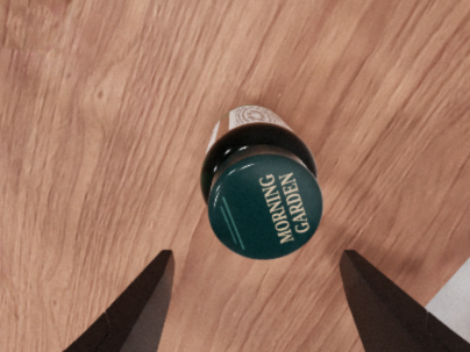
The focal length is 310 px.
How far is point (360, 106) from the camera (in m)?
0.192
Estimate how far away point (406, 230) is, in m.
0.226
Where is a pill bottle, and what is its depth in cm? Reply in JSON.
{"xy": [270, 209], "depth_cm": 10.0}
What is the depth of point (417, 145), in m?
0.202
